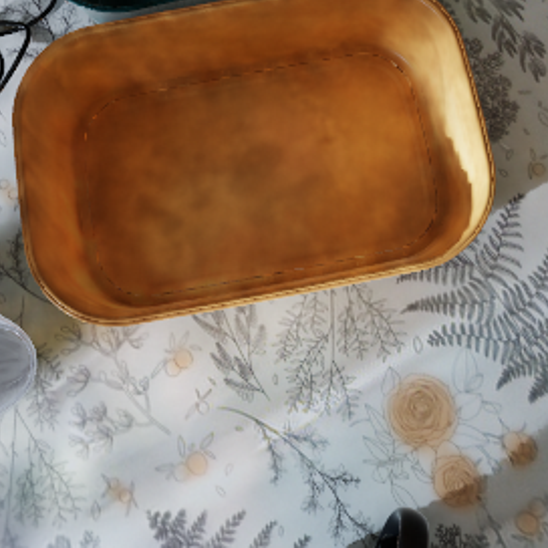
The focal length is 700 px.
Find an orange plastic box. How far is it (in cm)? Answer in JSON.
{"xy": [301, 154], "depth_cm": 42.9}
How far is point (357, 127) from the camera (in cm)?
43.1
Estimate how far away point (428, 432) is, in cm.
39.4
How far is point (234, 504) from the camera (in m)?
0.388
